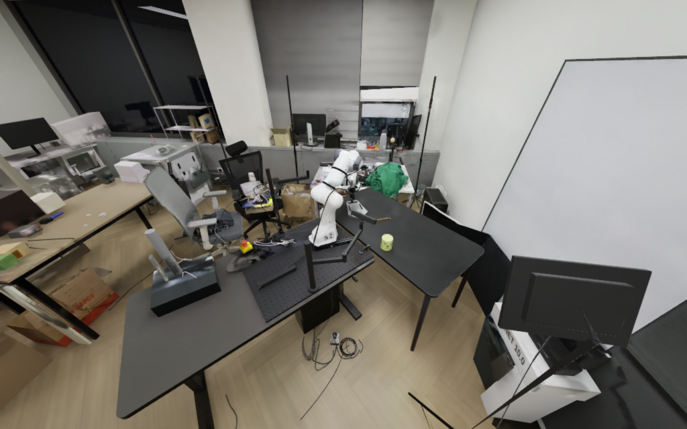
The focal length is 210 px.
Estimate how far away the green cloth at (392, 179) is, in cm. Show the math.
Real size ≈ 40.9 cm
Endpoints: (374, 170), (403, 185)
Apparent size = √((403 − 374)² + (185 − 170)²) = 33 px
Depth = focal length × real size ÷ apparent size = 210 × 40.9 ÷ 33 = 260.3 cm
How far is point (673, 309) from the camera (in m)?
0.824
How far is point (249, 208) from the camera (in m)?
2.479
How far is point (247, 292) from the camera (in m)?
1.300
